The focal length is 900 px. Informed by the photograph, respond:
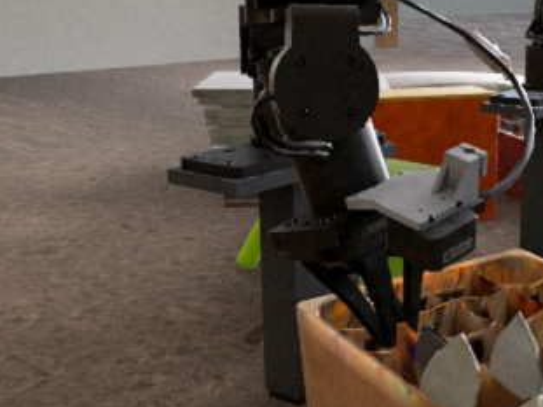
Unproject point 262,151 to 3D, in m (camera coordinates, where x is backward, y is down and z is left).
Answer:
(-0.781, -0.045, 0.006)

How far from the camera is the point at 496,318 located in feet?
2.57

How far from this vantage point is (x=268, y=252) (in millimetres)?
827

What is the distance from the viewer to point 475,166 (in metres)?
0.51

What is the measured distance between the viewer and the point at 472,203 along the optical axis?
1.749 feet

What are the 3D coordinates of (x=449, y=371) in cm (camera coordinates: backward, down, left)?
(-56.8, 10.8, -11.4)

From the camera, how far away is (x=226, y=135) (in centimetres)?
155.3

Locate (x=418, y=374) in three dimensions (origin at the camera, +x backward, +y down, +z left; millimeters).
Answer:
(-608, 118, -100)

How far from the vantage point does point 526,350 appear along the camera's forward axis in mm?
568

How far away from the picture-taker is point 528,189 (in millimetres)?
1181

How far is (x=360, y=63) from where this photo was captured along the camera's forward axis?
0.48 meters

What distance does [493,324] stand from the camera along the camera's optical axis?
0.71 m
